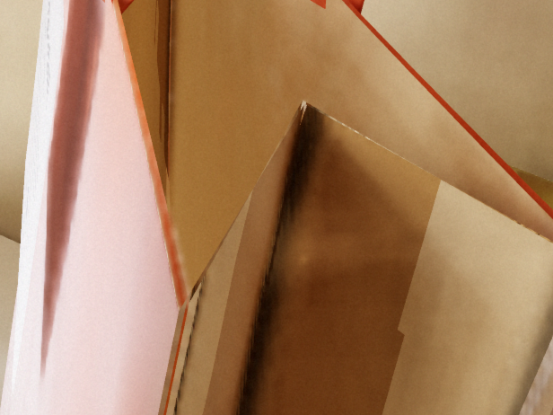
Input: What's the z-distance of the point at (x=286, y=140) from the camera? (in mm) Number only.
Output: 71
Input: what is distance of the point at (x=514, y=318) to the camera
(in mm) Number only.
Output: 63
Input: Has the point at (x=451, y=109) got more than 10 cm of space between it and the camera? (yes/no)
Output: no
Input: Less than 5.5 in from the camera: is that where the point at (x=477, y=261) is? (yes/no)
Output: yes
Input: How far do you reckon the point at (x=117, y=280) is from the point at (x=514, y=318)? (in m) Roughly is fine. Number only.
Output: 0.03
